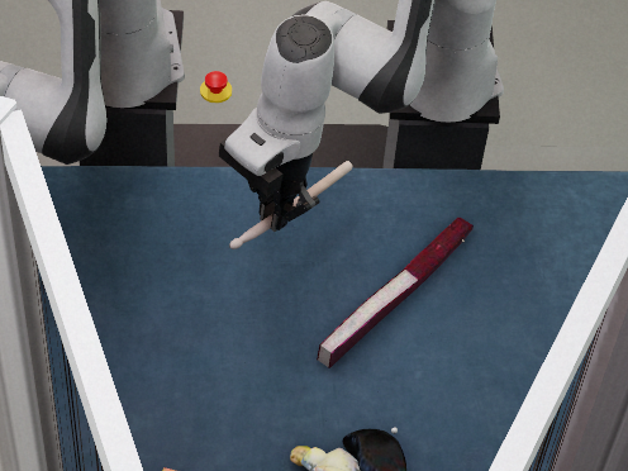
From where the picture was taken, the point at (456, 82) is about 237 cm away.
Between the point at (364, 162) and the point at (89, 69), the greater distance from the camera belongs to the point at (364, 162).
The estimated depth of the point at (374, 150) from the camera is 313 cm.
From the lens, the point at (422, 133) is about 244 cm away.
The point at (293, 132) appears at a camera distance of 198 cm.
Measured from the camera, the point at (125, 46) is 232 cm away.
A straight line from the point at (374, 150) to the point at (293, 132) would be 117 cm long.
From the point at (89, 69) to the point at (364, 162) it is 128 cm.
